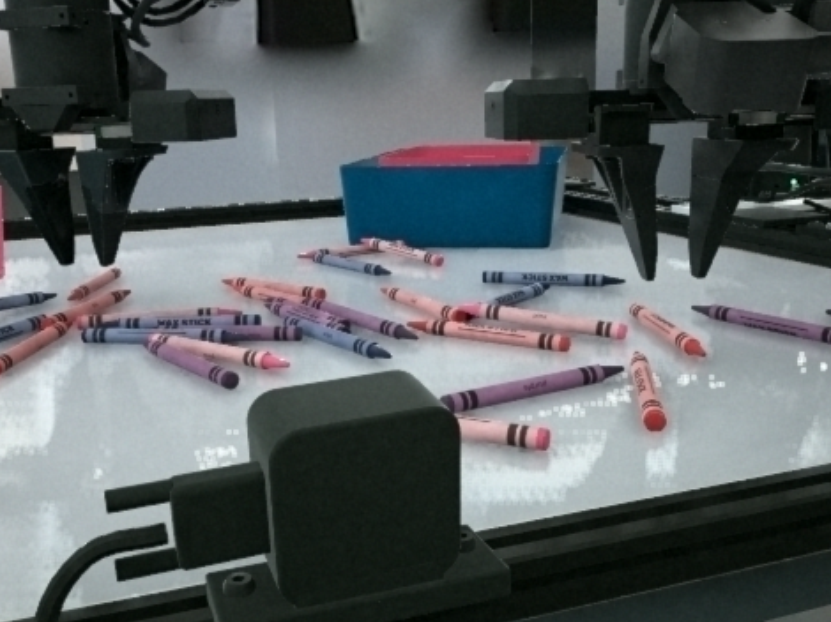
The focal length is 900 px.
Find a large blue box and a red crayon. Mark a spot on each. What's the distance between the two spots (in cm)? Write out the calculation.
Large blue box: at (460, 198), depth: about 73.5 cm
Red crayon: at (685, 343), depth: about 42.9 cm
Offset across the image: about 14.1 cm
Depth offset = 73.5 - 42.9 = 30.6 cm
Distance = sqrt(offset across the image^2 + depth offset^2) = sqrt(14.1^2 + 30.6^2) = 33.7 cm
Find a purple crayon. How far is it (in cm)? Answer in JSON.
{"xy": [274, 331], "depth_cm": 47.4}
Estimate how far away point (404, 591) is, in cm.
22.1
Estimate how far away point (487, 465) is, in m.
0.309
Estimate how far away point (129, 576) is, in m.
0.206
